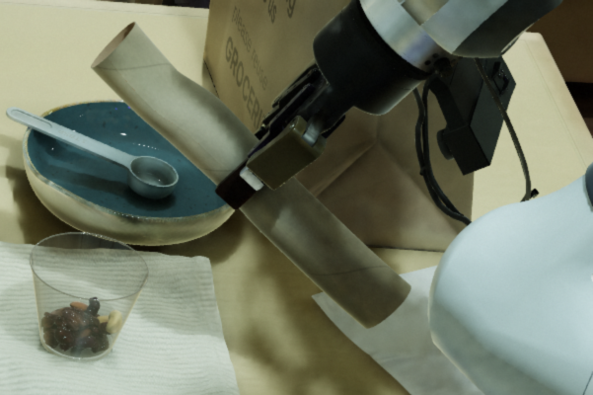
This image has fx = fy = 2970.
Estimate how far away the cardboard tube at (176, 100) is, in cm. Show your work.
Actual span ~ 4.5 cm
Edge pixels: (152, 127), (194, 82)
Apparent span = sqrt((194 - 152)**2 + (127 - 82)**2) = 62 px
Distance = focal length * actual span / apparent span = 2970 * 4.5 / 62 = 215.6 cm
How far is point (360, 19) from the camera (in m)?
2.025
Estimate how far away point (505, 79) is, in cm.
210.8
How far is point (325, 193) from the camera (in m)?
2.393
